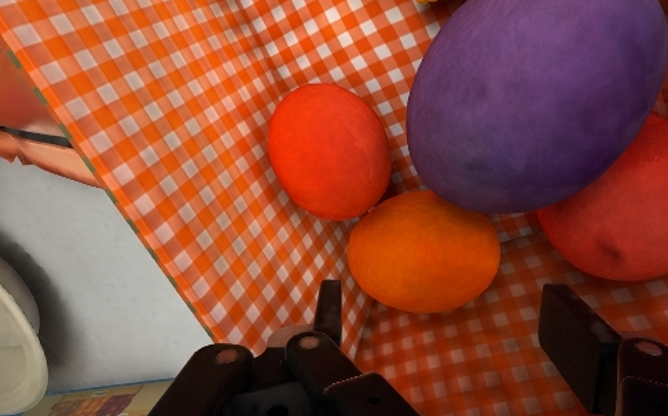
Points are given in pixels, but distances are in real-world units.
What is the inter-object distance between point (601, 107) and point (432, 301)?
3.52 inches

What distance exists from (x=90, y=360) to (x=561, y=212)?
1.093ft

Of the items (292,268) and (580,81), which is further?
(292,268)

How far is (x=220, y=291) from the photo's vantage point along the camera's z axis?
0.536 feet

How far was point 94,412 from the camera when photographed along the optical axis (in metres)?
0.34

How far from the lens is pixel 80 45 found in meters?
0.14

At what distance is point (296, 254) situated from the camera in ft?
0.65

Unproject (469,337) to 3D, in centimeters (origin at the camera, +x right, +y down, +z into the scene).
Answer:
(5.3, 5.1, 19.4)

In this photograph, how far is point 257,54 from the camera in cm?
20.0

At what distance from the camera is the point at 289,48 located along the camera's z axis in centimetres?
20.0

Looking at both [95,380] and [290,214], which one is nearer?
[290,214]

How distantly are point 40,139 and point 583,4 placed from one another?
0.27 meters

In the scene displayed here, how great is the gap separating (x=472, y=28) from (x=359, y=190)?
6.6 centimetres

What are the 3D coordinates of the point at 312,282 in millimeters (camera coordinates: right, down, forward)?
(-9, 30, 202)

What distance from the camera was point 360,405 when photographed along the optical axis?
0.287 ft

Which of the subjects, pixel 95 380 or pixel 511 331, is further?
pixel 95 380

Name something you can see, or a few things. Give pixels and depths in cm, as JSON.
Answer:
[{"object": "red orange toy", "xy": [345, 173], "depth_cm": 16.9}, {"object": "purple toy", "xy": [527, 109], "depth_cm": 12.5}, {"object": "yellow-orange oval toy", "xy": [461, 247], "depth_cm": 17.5}]

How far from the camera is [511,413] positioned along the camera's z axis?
0.538ft
